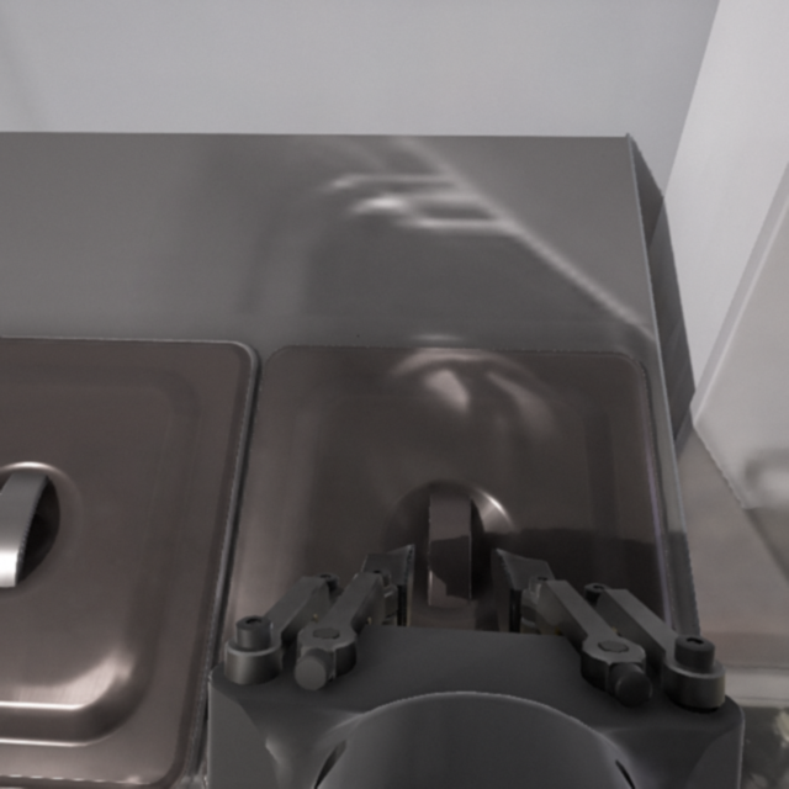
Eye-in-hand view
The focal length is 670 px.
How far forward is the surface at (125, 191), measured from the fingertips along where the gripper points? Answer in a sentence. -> The remaining forward travel before the fingers are even with the surface at (125, 191) is 105 mm.
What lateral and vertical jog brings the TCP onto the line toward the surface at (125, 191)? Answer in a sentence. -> Lining the jaws up with the surface at (125, 191) requires a translation of 163 mm to the left and 151 mm up.
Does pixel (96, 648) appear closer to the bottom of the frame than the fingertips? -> Yes.
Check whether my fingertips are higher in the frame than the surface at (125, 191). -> No.
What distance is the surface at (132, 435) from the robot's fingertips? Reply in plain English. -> Straight-line range from the fingertips to the surface at (132, 435): 135 mm.
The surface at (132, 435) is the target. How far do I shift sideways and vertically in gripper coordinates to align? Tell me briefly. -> Shift 126 mm to the left and 37 mm up.
